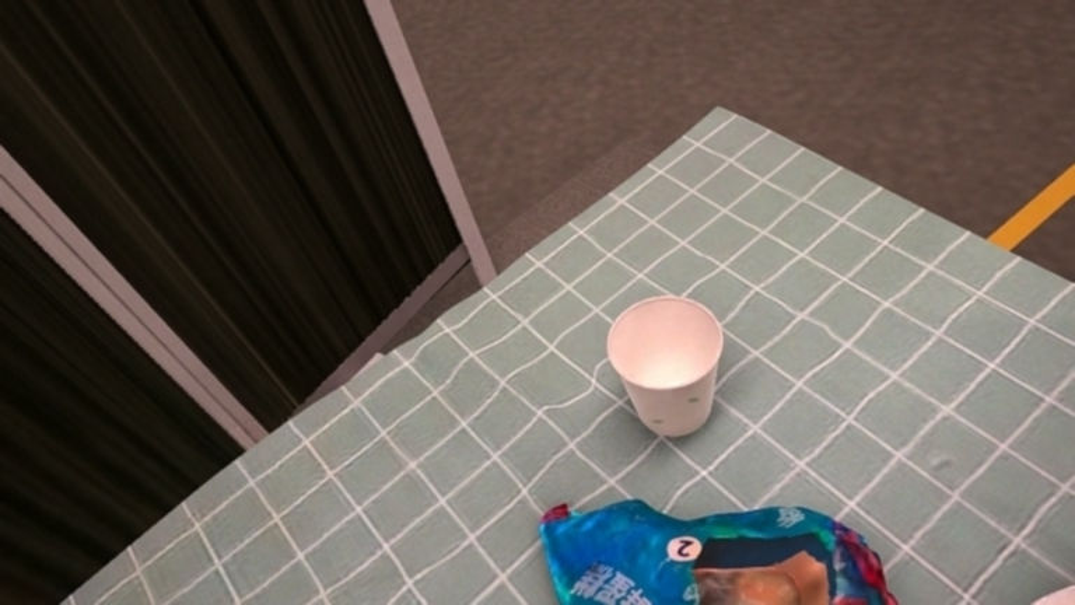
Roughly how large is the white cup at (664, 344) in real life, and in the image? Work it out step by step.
Real size ≈ 9.2 cm
Endpoints: (649, 428), (673, 297)
Size in the image = √((673 − 649)² + (428 − 297)²) = 133 px
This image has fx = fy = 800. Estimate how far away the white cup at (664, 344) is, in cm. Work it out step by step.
Depth = focal length × real size / size in the image = 800 × 9.2 / 133 = 55.3 cm
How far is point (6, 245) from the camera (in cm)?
90.3
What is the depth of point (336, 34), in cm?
115.3
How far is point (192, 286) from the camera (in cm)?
114.8
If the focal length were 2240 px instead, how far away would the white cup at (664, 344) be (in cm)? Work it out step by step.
Depth = focal length × real size / size in the image = 2240 × 9.2 / 133 = 154.9 cm
